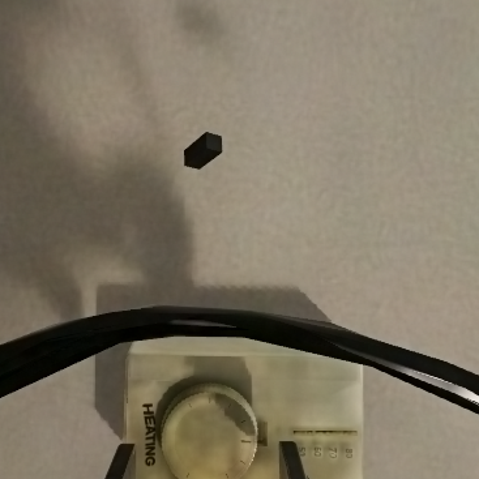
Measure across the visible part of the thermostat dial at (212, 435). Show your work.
Real size: about 4.3 cm
Endpoints: (160, 435), (257, 435)
Size in pixels = 257 - 160 = 97 px
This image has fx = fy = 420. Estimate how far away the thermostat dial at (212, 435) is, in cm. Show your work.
Distance = focal length * real size / size in pixels = 420 * 4.3 / 97 = 18.6 cm
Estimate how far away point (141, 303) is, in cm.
23.8
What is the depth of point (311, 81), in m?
0.244
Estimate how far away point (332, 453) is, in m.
0.194
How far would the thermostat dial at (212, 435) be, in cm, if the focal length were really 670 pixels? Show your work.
Distance = focal length * real size / size in pixels = 670 * 4.3 / 97 = 29.7 cm
